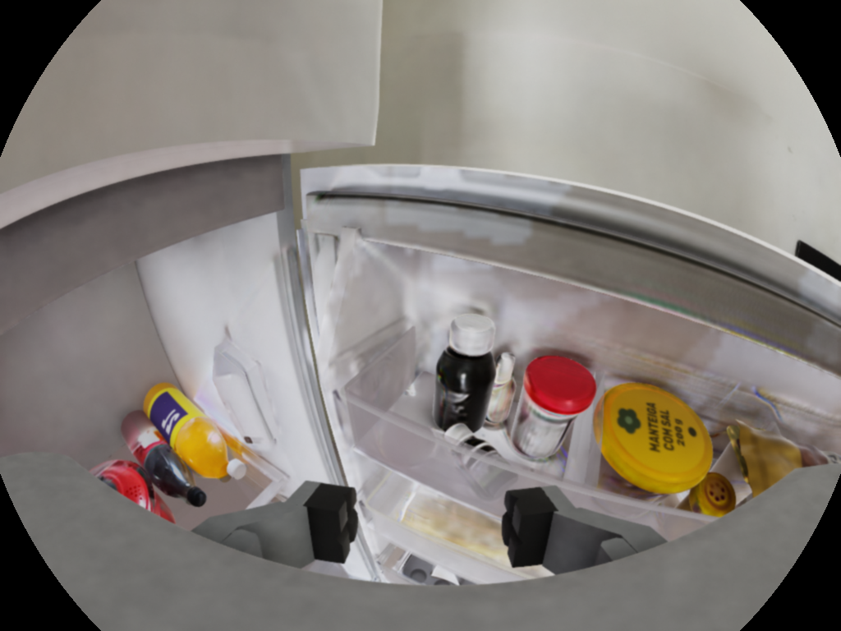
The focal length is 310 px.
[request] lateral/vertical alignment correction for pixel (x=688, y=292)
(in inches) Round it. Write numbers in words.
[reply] right five inches, then up three inches
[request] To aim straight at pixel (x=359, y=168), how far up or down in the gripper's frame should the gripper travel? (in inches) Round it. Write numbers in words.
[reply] up six inches
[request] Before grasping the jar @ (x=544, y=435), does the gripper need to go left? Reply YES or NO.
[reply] NO
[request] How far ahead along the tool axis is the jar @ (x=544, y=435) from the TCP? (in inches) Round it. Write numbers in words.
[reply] five inches
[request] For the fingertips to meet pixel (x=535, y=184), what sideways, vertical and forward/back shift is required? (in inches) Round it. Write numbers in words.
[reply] right two inches, then up five inches, then forward two inches
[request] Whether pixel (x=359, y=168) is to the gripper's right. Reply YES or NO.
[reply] NO
